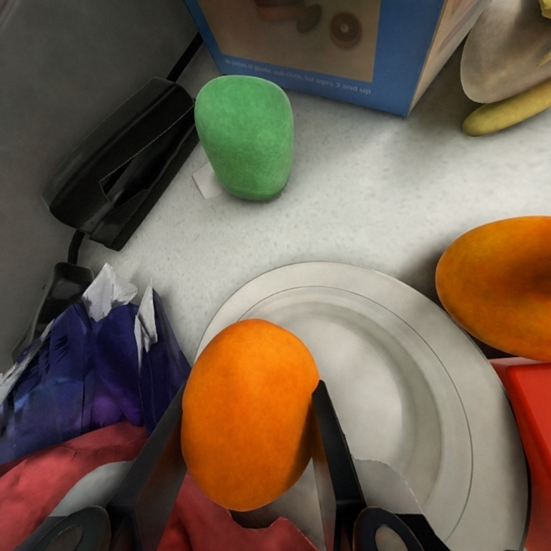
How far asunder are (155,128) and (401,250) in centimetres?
21.2

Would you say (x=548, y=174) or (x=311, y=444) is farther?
(x=548, y=174)

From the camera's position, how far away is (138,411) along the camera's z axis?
0.118m

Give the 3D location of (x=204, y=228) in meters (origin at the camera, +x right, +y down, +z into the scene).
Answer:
(-0.063, -0.042, 0.166)

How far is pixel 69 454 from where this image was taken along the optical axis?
0.297 feet

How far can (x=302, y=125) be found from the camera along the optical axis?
152 millimetres

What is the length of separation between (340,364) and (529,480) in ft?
0.231

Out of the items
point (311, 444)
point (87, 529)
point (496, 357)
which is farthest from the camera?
point (496, 357)

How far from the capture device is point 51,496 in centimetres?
8.0

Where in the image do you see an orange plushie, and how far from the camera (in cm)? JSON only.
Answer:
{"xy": [242, 384], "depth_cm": 5.9}

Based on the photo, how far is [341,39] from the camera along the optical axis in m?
0.111

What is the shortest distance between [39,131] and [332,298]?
0.266 meters

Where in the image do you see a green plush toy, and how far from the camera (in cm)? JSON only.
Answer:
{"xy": [237, 147], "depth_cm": 10.3}

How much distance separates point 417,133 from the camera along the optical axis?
0.398ft

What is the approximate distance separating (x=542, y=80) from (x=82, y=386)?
294 millimetres

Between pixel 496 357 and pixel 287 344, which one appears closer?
pixel 287 344

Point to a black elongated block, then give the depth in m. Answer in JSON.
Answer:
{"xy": [163, 105], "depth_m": 0.152}

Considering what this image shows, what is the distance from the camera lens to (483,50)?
0.081 m

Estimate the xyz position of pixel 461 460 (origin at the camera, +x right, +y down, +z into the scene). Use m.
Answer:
(0.076, 0.075, 0.076)

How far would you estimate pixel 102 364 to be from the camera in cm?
12.5
